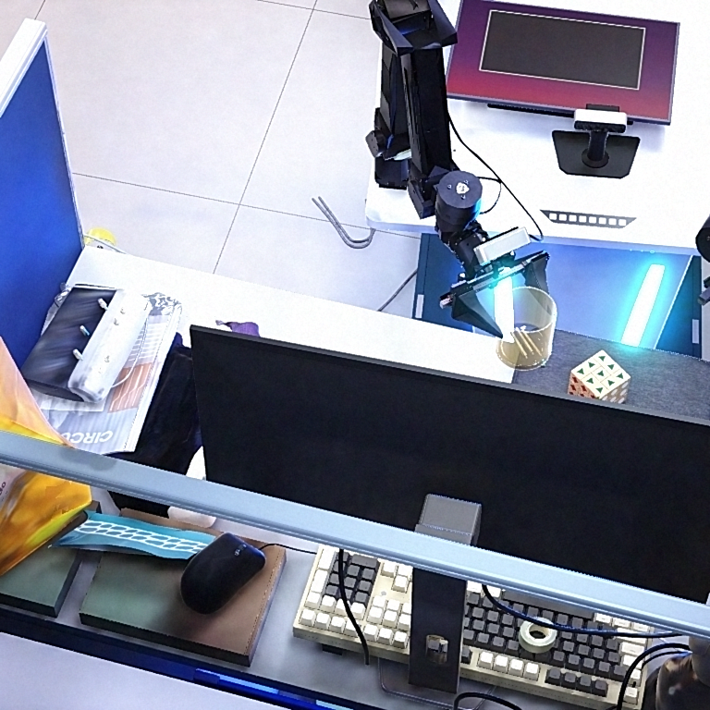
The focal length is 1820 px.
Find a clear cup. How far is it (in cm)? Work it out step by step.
Pixel: (529, 315)
Edges: (521, 370), (529, 286)
Span in pixels = sqrt((529 - 521)^2 + (370 - 286)^2) = 84 px
True span: about 11.4 cm
Depth = focal length * true span / span in pixels = 1820 * 11.4 / 84 = 247.0 cm
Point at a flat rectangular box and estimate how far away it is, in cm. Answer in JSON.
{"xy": [129, 579], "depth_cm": 233.2}
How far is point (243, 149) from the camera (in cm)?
382.2
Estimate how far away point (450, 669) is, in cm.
221.2
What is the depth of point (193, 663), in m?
2.311
